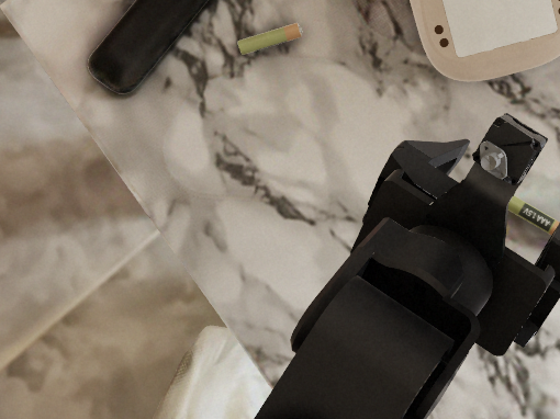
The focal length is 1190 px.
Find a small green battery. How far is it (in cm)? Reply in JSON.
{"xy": [244, 45], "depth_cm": 80.3}
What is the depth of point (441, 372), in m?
0.560
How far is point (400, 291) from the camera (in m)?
0.589
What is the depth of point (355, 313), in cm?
55.5
